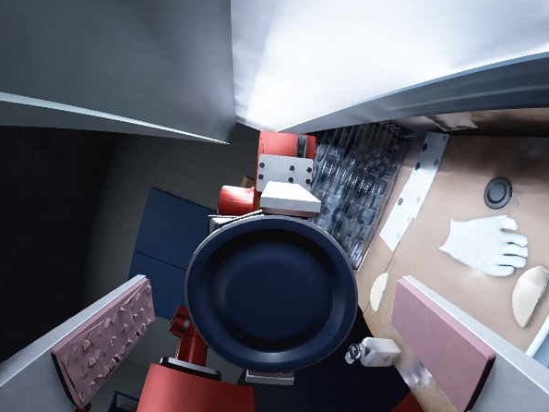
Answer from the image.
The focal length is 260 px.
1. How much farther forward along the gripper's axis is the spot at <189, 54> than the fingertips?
Depth-wise, along the approach, the spot at <189, 54> lies in front of the fingers by 0.026 metres.
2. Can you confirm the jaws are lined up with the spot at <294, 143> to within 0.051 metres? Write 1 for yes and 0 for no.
0
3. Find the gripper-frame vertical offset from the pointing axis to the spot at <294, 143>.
The up/down offset of the spot at <294, 143> from the tool axis, in the gripper frame, is 0.074 metres up.
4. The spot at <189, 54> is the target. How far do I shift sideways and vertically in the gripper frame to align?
To center the spot at <189, 54> on the tool axis, the gripper moves 0.041 metres to the left and 0.108 metres up.
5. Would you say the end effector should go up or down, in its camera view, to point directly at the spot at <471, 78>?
To point right at the spot at <471, 78>, the image-frame shift for the gripper is up.
